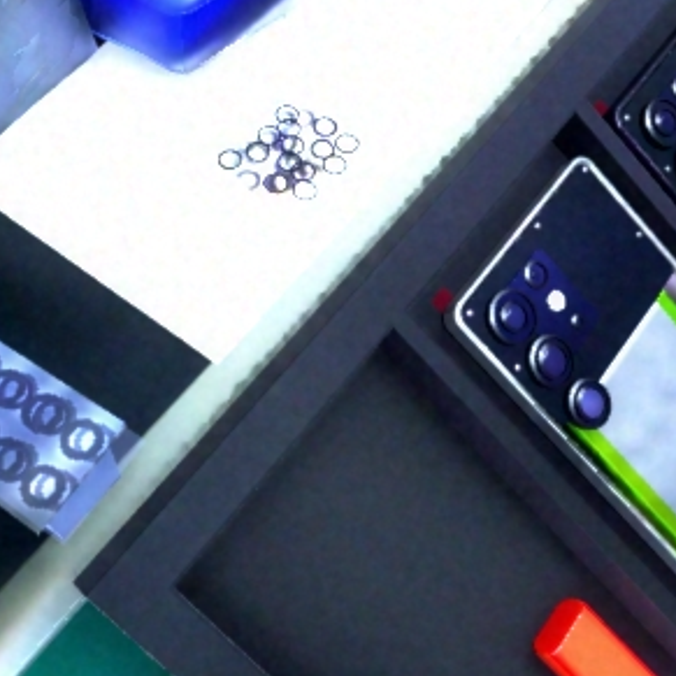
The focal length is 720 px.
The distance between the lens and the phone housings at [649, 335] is 25.5 cm.
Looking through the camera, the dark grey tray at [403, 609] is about 20.6 cm away.
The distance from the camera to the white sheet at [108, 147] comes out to 33.4 cm.
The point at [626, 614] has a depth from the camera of 24.1 cm.
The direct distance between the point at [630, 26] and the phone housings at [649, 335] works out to 10.1 cm.
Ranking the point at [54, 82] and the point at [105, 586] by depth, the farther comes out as the point at [54, 82].
